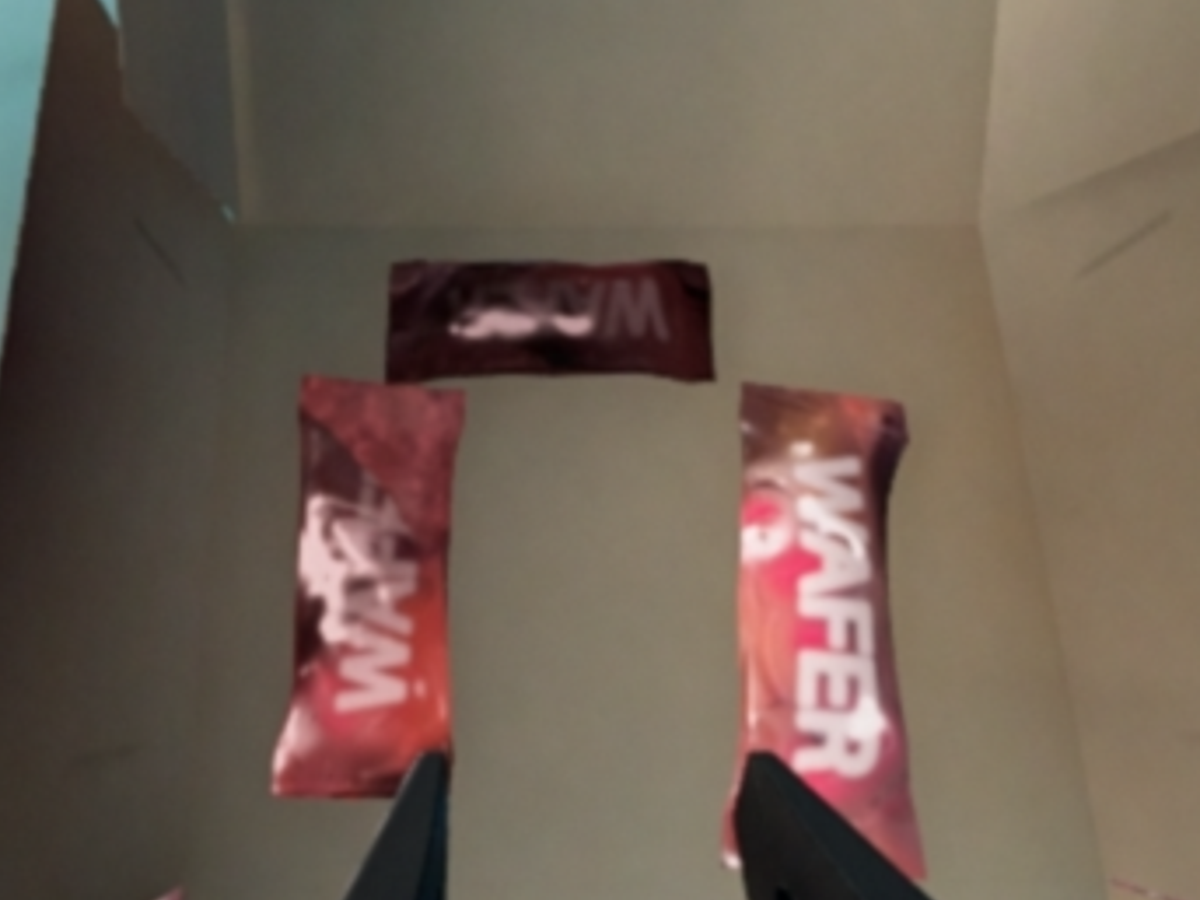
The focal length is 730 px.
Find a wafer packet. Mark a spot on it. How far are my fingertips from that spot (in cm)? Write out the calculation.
Where the fingertips would meet: at (595, 787), depth ≈ 9.6 cm
Wafer packet: at (596, 330), depth ≈ 16.6 cm
Forward = object depth - fingertip depth = 16.6 - 9.6 = 7.0 cm
Right of the fingertips ≈ 1.0 cm
Down from the fingertips ≈ -7.5 cm
Straight-line distance = sqrt(forward^2 + right^2 + down^2) = sqrt(7.0^2 + 1.0^2 + (-7.5)^2) = 10.3 cm
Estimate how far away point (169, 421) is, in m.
0.148
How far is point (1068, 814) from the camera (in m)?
0.154
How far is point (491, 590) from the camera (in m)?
0.166
